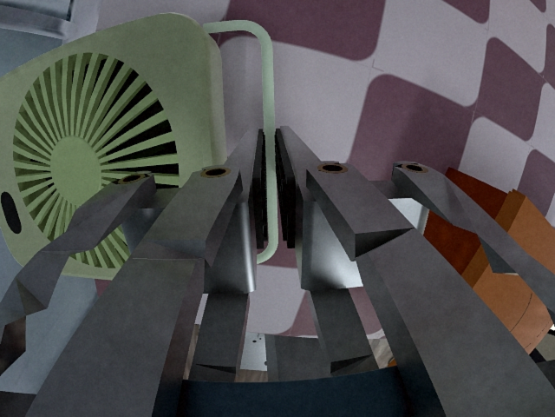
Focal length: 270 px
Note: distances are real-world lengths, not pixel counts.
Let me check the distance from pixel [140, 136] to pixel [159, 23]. Roughly 55 mm
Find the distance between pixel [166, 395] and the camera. Roughly 14 mm
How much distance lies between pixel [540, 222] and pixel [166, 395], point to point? Roughly 188 mm
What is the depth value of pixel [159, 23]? Roughly 84 mm
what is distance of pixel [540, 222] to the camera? Roughly 104 mm
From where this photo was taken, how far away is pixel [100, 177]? Roughly 105 mm
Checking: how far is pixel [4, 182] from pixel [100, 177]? Roughly 89 mm
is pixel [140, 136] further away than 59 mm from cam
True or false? True
